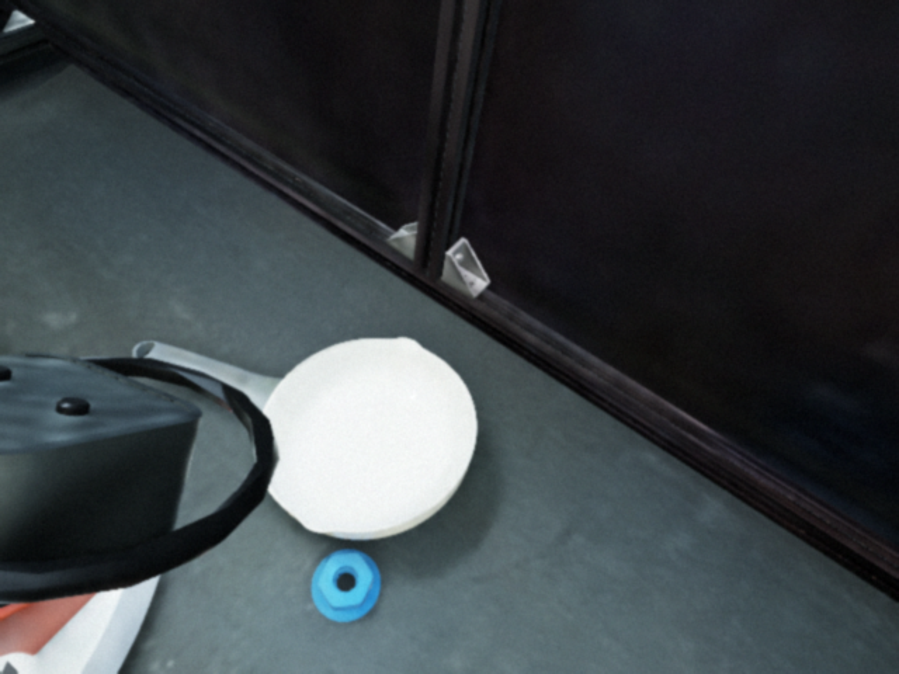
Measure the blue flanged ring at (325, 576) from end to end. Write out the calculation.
Physical size ≈ 3.4 cm
Edge pixels: (311, 585), (380, 585)
Apparent size = 380 − 311 = 69 px
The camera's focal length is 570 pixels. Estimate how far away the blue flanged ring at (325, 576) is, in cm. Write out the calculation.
Depth = focal length × physical size ÷ apparent size = 570 × 3.4 ÷ 69 = 28.1 cm
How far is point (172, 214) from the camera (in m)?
0.424
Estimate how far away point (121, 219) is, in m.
0.415
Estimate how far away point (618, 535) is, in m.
0.325
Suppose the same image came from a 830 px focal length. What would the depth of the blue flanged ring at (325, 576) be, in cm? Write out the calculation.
Depth = focal length × physical size ÷ apparent size = 830 × 3.4 ÷ 69 = 40.9 cm
